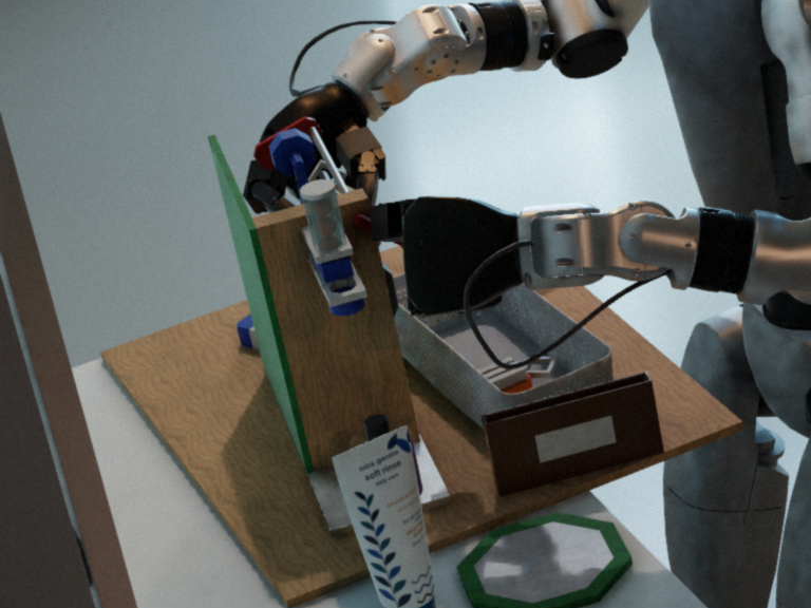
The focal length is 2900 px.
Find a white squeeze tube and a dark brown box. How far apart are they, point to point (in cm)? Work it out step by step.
White squeeze tube: pixel (390, 507), depth: about 201.2 cm
Dark brown box: pixel (596, 438), depth: about 218.6 cm
Gap across the image: about 15.0 cm
Depth gap = 218.6 - 201.2 = 17.4 cm
Straight-line distance = sqrt(gap across the image^2 + depth gap^2) = sqrt(15.0^2 + 17.4^2) = 23.0 cm
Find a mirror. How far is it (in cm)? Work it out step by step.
Pixel: (515, 581)
Edges: (464, 589), (624, 543)
Size in the image = sqrt((624 - 464)^2 + (589 - 543)^2) = 166 px
Physical size: about 12.1 cm
Depth = focal length * physical size / size in the image = 2900 * 12.1 / 166 = 211.4 cm
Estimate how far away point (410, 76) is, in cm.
244.4
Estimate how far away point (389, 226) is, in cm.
212.0
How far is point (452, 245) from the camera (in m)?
2.080
